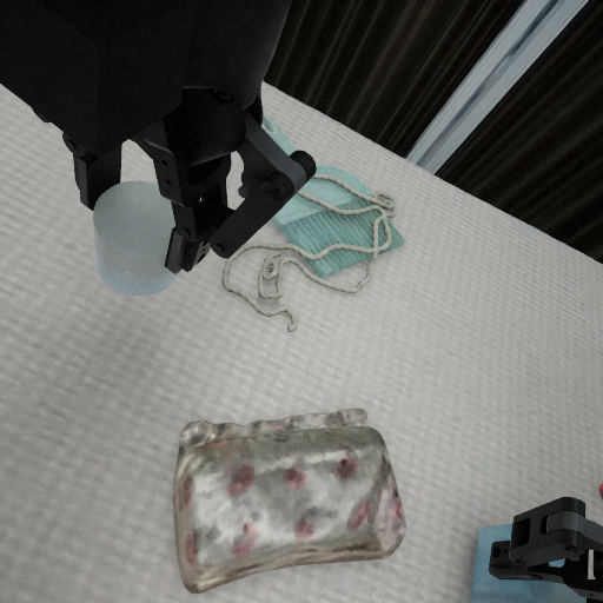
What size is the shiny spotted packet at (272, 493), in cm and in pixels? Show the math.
True size ≈ 14.9 cm
Endpoints: (173, 512), (393, 470)
Size in the image = √((393 - 173)² + (512 - 470)²) = 224 px
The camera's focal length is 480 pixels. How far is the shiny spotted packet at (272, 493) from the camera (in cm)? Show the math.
Depth = focal length · true size / size in the image = 480 · 14.9 / 224 = 31.9 cm
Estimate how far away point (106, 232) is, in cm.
24.1
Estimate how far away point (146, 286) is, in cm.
26.8
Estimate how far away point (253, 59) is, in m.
0.146
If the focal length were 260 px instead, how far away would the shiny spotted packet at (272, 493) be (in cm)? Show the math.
Depth = focal length · true size / size in the image = 260 · 14.9 / 224 = 17.3 cm
